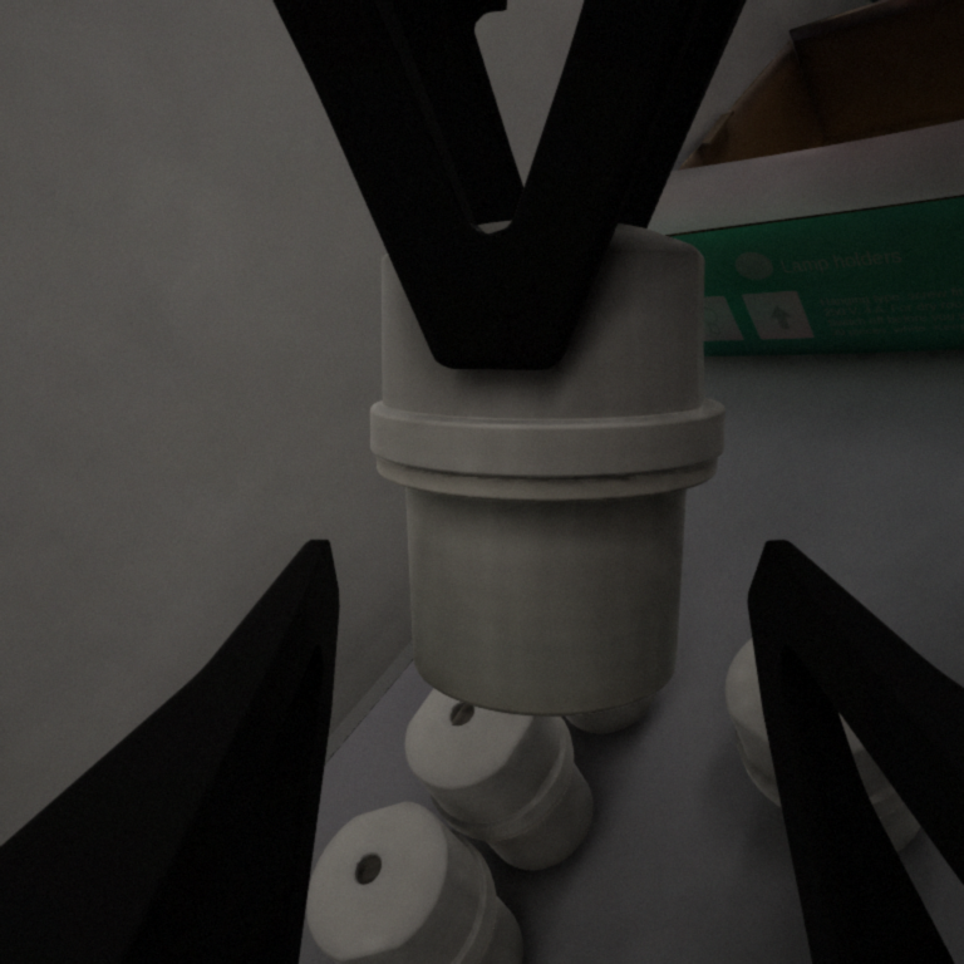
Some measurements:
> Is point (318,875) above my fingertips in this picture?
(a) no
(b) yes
a
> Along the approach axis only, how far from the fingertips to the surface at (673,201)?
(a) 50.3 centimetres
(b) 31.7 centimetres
b
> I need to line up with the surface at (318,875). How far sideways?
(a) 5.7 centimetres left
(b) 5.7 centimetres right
a
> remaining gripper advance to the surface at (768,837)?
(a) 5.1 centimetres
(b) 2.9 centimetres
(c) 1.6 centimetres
b
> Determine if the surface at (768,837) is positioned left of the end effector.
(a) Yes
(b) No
b
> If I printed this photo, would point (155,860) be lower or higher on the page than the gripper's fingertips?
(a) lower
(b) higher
a
